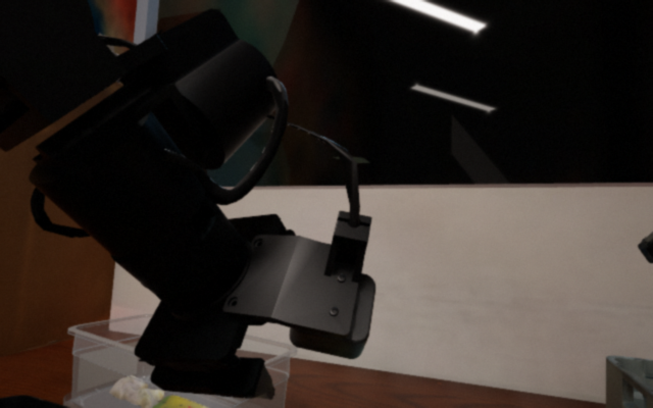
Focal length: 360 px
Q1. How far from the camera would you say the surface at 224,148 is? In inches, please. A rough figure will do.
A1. 8 inches

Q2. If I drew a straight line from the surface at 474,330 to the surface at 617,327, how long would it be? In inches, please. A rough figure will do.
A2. 8 inches

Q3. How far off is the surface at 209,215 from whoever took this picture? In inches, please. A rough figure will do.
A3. 8 inches

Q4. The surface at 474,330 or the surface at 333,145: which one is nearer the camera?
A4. the surface at 333,145

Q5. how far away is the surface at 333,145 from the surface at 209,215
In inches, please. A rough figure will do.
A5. 3 inches

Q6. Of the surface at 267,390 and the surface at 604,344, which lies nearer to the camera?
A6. the surface at 267,390

